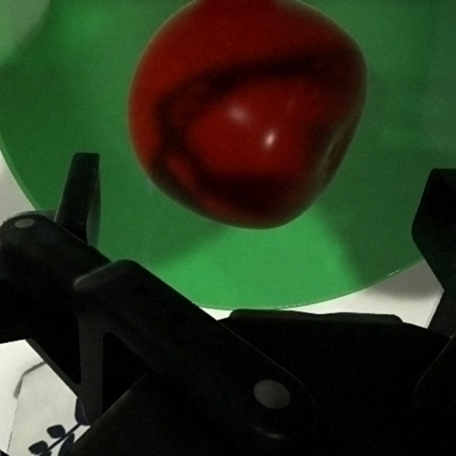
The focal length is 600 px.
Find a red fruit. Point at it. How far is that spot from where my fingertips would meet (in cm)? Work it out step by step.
Where the fingertips would meet: at (254, 169), depth ~ 17.0 cm
Red fruit: at (274, 109), depth ~ 16.4 cm
Ahead = object depth - fingertip depth = 16.4 - 17.0 = -0.6 cm
Right of the fingertips ~ 0.5 cm
Down from the fingertips ~ -1.6 cm
Total distance = sqrt(ahead**2 + right**2 + down**2) = sqrt((-0.6)**2 + 0.5**2 + (-1.6)**2) = 1.8 cm
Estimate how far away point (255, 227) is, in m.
0.195
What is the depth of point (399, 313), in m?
0.322
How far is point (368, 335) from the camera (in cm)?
9.9
